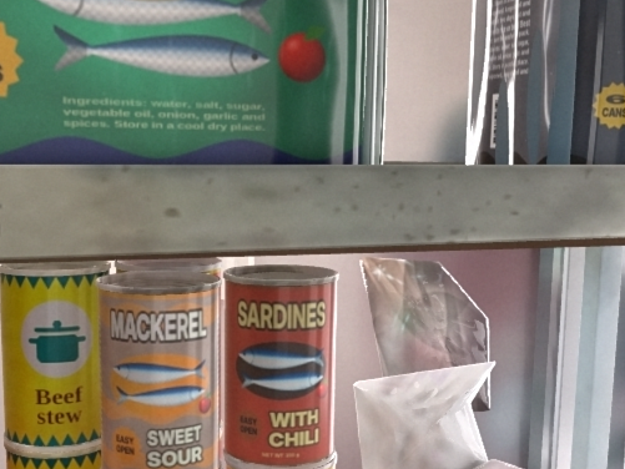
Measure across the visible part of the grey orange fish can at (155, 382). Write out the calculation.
True size: about 5.0 cm
Edge pixels: (100, 382), (219, 382)
Size in the image = 219 - 100 = 119 px
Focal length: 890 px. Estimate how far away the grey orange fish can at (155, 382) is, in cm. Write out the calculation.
Distance from the camera = focal length * true size / size in the image = 890 * 5.0 / 119 = 37.4 cm
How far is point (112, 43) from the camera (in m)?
0.242
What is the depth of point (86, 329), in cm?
42.0
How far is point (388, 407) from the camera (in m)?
0.800
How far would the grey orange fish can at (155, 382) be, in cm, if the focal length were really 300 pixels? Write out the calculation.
Distance from the camera = focal length * true size / size in the image = 300 * 5.0 / 119 = 12.6 cm
